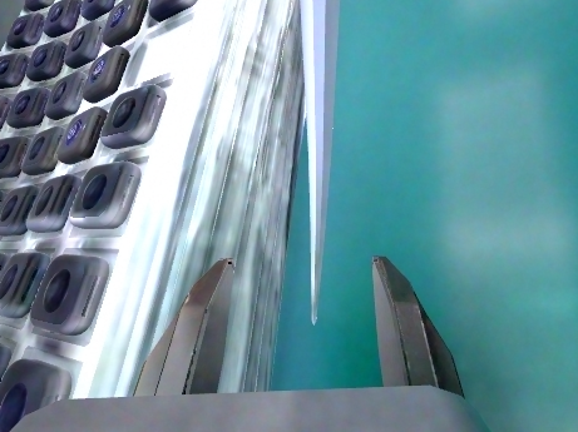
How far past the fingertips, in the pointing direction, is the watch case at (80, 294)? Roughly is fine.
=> 0.02 metres
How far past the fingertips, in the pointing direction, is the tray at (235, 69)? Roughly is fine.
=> 0.17 metres
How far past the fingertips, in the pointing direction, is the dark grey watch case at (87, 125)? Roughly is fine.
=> 0.14 metres
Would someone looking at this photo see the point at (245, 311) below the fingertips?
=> Yes
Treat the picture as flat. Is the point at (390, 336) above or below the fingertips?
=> Below
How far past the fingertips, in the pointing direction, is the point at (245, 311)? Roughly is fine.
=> 0.04 metres
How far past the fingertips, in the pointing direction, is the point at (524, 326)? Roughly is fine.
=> 0.01 metres
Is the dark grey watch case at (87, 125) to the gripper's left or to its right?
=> Left
